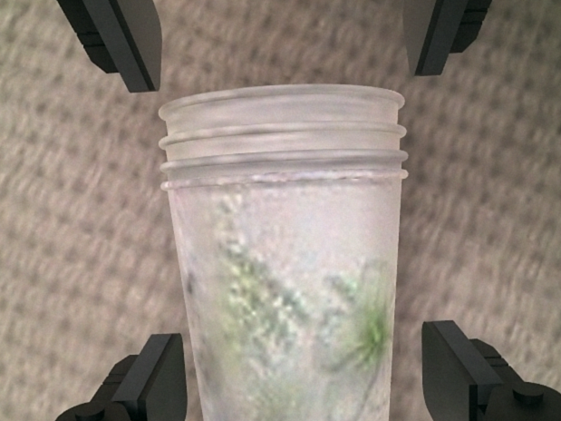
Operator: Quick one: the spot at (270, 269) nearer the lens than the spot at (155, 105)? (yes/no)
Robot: Yes
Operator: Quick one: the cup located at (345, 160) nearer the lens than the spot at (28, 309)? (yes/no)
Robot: Yes
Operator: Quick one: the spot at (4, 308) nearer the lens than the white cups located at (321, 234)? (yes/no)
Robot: No
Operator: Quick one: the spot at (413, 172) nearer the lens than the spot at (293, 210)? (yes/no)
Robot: No
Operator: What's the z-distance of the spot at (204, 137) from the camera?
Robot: Somewhere near 0.148 m.
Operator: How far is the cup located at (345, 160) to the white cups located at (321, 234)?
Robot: It's about 0.019 m.
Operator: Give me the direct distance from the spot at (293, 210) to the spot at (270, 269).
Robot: It comes to 0.015 m.
